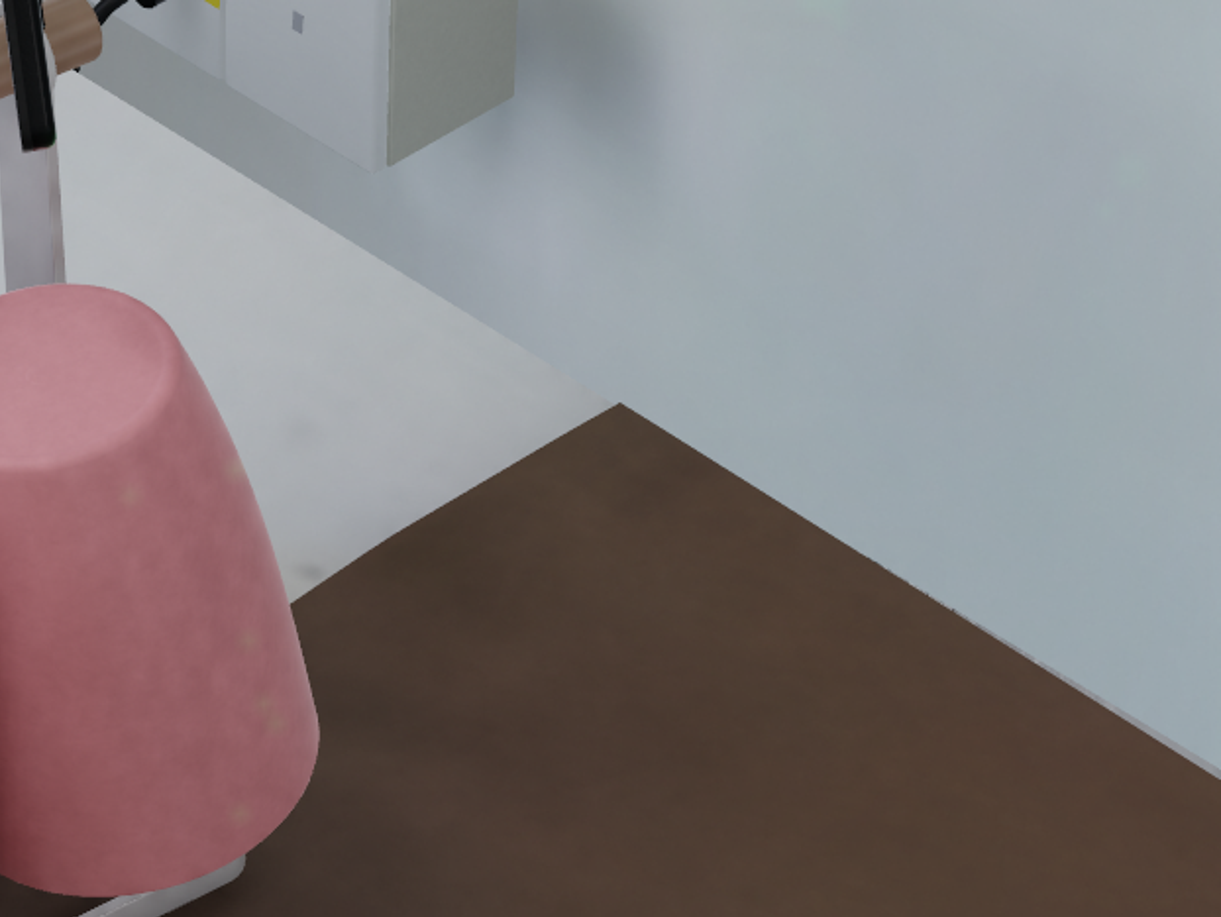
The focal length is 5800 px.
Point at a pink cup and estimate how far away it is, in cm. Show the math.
Pixel: (163, 753)
Edge pixels: (51, 285), (160, 889)
Size in pixels = sqrt((160 - 51)**2 + (889 - 285)**2) = 614 px
Physical size ~ 12.2 cm
Distance = focal length * physical size / size in pixels = 5800 * 12.2 / 614 = 115.2 cm
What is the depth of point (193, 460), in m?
1.098
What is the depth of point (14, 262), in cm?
119.1
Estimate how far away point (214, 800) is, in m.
1.134
